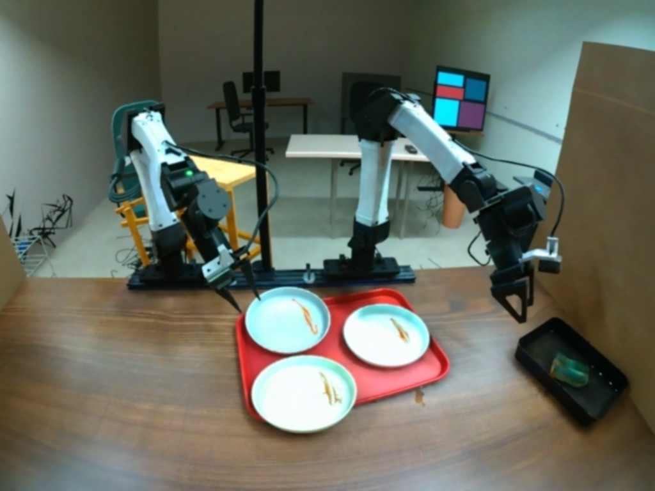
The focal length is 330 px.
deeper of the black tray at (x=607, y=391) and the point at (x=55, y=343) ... point at (x=55, y=343)
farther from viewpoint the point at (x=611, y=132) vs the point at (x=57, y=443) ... point at (x=611, y=132)
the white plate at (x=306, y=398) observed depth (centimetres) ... 55.1
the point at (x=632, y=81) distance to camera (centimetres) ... 46.8
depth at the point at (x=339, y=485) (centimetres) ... 42.4
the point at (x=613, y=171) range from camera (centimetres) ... 57.8
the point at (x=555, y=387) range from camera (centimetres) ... 52.7
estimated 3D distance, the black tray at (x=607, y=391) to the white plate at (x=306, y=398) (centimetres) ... 67.2
